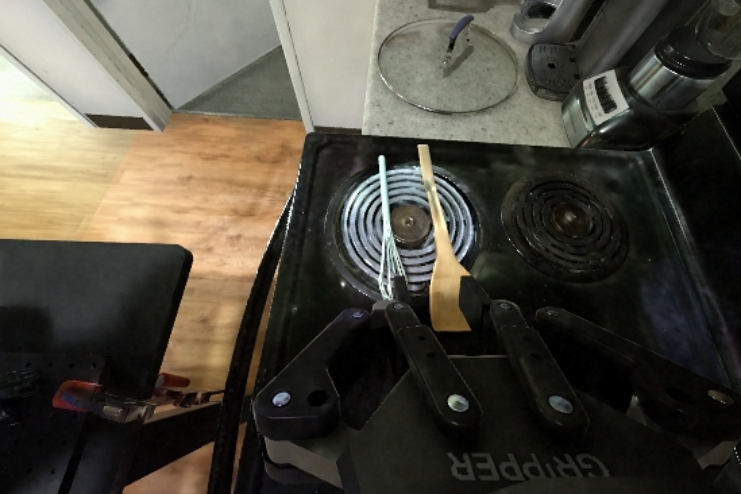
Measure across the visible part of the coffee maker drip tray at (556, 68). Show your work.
Actual size ≈ 9.4 cm
Edges: (533, 68), (575, 68)
Size in the image = 575 − 533 = 42 px
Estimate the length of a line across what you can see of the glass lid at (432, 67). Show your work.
Actual size ≈ 30.9 cm
Edges: (379, 72), (518, 60)
Size in the image = √((518 − 379)² + (72 − 60)²) = 140 px
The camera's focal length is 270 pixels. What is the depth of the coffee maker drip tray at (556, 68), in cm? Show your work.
Depth = focal length × actual size / size in the image = 270 × 9.4 / 42 = 60.4 cm
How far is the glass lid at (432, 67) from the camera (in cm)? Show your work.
Depth = focal length × actual size / size in the image = 270 × 30.9 / 140 = 59.6 cm
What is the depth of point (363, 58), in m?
1.171
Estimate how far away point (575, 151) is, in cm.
44.3
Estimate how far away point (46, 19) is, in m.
1.104
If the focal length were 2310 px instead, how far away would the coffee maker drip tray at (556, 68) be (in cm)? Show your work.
Depth = focal length × actual size / size in the image = 2310 × 9.4 / 42 = 517.0 cm
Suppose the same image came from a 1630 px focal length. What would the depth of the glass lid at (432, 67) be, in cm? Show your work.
Depth = focal length × actual size / size in the image = 1630 × 30.9 / 140 = 359.8 cm
